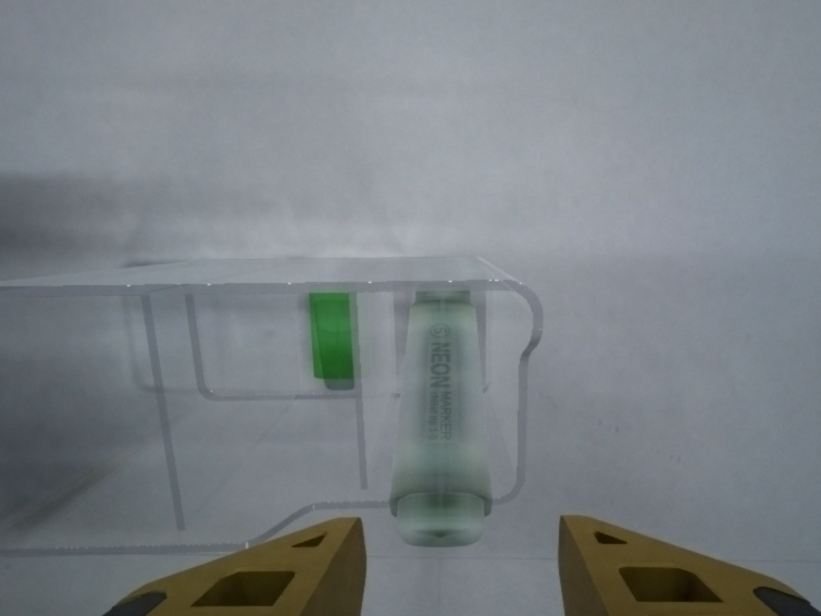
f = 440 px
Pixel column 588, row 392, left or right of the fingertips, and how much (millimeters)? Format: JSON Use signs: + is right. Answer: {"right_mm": 57}
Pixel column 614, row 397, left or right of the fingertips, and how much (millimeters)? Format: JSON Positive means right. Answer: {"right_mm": 69}
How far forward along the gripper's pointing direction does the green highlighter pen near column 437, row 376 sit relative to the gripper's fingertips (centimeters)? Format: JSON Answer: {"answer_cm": 4.9}
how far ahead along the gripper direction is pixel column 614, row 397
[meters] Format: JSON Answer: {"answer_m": 0.113}
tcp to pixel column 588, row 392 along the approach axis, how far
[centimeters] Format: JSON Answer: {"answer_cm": 11.3}
